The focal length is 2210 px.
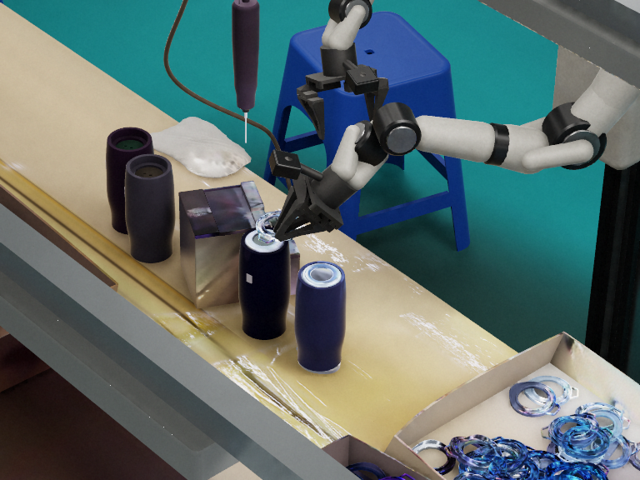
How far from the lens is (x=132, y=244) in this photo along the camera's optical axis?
12.019 ft

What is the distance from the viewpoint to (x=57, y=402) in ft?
11.138

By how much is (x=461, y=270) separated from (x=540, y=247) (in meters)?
0.203

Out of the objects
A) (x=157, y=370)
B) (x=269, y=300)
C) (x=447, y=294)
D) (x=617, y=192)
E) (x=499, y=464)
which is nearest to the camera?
(x=157, y=370)

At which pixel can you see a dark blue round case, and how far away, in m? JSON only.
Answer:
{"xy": [311, 339], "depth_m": 3.400}

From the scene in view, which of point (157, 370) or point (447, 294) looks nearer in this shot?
point (157, 370)

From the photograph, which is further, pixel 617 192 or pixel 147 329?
pixel 617 192

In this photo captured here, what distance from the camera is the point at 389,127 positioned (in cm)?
329.0

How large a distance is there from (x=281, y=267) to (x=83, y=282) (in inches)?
47.63

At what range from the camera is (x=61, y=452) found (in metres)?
3.305

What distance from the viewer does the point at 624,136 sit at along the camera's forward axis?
11.741 ft

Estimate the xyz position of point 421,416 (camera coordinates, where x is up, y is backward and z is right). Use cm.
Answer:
(-26.2, -329.2, 15.1)

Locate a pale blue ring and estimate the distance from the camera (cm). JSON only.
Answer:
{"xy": [542, 378], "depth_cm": 343.5}

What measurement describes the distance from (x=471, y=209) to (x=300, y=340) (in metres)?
1.724

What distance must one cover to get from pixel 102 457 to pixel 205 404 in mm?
1236

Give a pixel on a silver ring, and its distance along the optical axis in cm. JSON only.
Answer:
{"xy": [261, 232], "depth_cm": 340.7}

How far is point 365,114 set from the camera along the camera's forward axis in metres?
4.656

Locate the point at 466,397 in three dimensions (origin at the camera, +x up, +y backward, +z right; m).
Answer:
(-0.240, -3.361, 0.222)

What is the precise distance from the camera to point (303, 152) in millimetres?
5256

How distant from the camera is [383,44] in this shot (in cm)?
478.9
